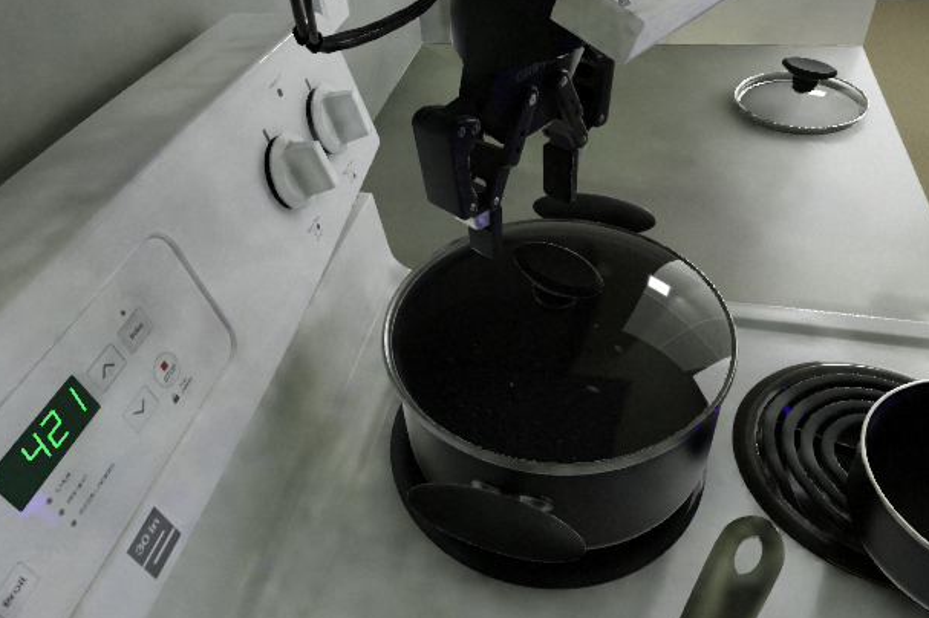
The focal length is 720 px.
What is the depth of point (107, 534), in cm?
33.4
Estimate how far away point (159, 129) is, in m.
0.410
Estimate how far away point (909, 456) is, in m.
0.495
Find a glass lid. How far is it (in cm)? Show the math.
Pixel: (563, 302)
Opposite edges: (381, 347), (738, 347)
Size in pixels = 738 − 381 = 357 px
Real size ≈ 22.7 cm
Distance = focal length × real size / size in pixels = 720 × 22.7 / 357 = 45.8 cm
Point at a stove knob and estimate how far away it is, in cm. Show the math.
Pixel: (305, 162)
Opposite edges: (279, 134), (312, 200)
Size in pixels = √((312 − 279)² + (200 − 134)²) = 74 px
Real size ≈ 5.1 cm
Distance = focal length × real size / size in pixels = 720 × 5.1 / 74 = 49.6 cm
